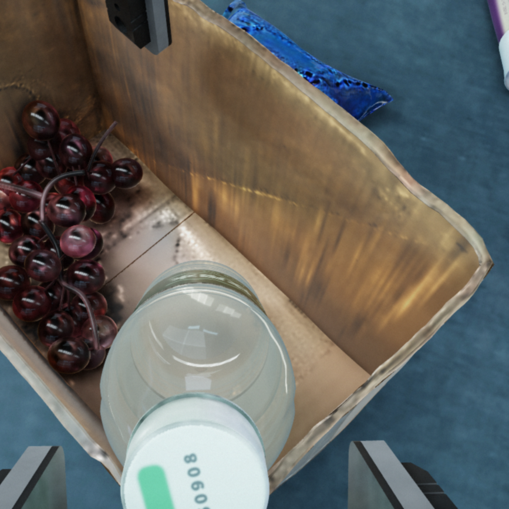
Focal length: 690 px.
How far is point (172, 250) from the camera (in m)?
0.394
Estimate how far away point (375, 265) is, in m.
0.281
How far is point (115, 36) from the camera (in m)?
0.323
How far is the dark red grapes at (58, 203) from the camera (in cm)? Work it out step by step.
Real size ≈ 12.1 cm
Endpoints: (38, 337), (72, 121)
Size in the image = √((72 − 38)² + (337 − 121)²) = 219 px
Depth = focal length × real size ÷ size in the image = 690 × 12.1 ÷ 219 = 38.1 cm
